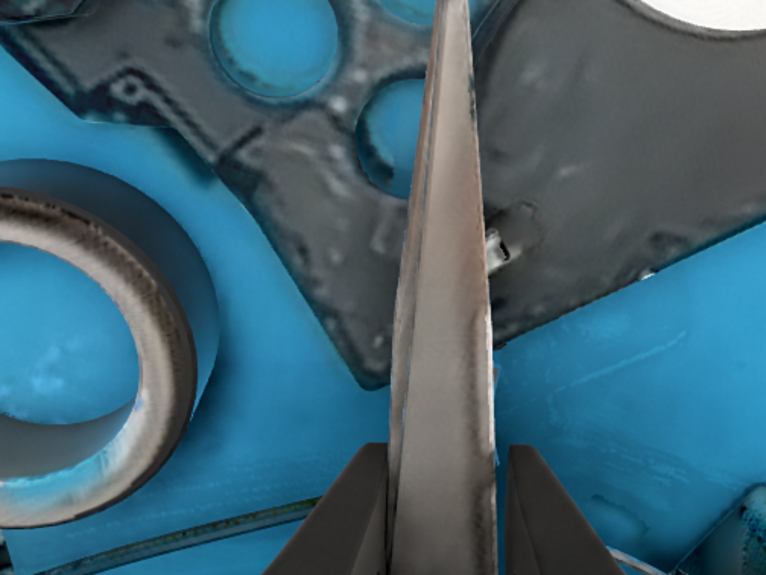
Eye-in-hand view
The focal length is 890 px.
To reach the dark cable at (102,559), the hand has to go left.
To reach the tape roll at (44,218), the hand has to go left.
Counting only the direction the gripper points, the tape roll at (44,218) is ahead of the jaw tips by 1.9 centimetres.
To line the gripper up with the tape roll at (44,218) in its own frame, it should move 5.3 centimetres left and 2.7 centimetres up.
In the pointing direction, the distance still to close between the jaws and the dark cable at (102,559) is 1.9 centimetres.
